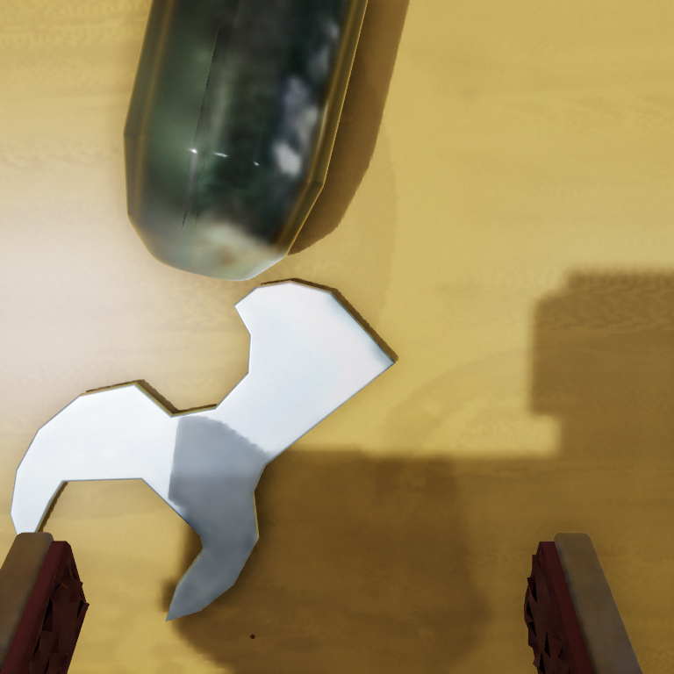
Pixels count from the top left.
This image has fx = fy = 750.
Q1. the depth at the green handled screwdriver near (275, 97)? Round it.
A1. 11 centimeters

Q2. distance from point (584, 352) to the green handled screwdriver near (275, 97)? Round it.
A2. 8 centimeters

Q3. I'm trying to figure out if the silver wrench near (121, 435) or point (211, 203) is closer to the camera. Which?
A3. point (211, 203)

Q4. What's the 3D distance the silver wrench near (121, 435) to point (211, 203)? Round it.
A4. 6 centimeters

Q5. If I'm looking through this camera, how far away is point (447, 221)? Round it.
A5. 14 centimeters

